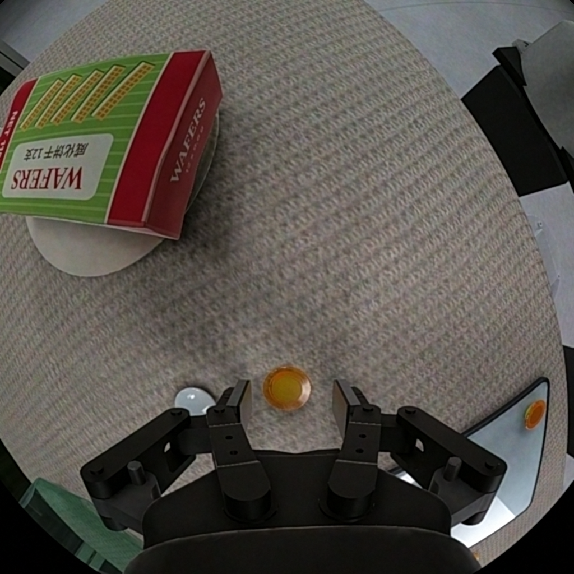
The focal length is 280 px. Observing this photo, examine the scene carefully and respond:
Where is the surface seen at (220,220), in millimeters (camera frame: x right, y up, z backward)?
(-41, 41, -164)

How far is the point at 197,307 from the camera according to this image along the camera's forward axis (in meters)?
0.167

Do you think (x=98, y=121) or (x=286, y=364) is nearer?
(x=98, y=121)

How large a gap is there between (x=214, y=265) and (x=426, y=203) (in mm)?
144

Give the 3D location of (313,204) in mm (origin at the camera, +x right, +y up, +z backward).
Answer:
(16, 50, -164)

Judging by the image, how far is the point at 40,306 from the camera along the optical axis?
6.51 inches

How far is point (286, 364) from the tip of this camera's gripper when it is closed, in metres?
0.024

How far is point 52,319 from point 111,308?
6.6 cm

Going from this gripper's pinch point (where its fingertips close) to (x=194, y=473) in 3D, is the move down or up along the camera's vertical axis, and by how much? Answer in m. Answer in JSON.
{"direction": "down", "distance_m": 0.081}

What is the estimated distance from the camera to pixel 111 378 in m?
0.169

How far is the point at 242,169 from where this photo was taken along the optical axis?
16.2cm

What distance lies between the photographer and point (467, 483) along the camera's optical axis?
60mm

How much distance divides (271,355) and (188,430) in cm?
7.7

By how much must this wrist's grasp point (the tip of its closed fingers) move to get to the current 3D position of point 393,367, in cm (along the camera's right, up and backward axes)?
(6.8, 1.0, -1.9)

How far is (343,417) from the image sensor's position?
123mm

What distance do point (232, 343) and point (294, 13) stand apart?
27.1 cm

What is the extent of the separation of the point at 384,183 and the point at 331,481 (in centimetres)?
16.5

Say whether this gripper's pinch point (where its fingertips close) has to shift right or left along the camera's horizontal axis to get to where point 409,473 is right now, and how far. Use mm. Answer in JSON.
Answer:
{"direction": "right", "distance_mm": 48}

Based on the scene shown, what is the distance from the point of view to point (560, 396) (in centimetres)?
17.6

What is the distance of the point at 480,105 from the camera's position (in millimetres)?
217

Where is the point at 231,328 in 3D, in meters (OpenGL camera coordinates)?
(-0.034, -0.026, -0.168)

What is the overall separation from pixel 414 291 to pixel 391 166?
83 millimetres

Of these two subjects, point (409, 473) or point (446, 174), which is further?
point (446, 174)

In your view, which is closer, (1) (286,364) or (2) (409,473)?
(2) (409,473)

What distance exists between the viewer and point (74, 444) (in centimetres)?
17.3
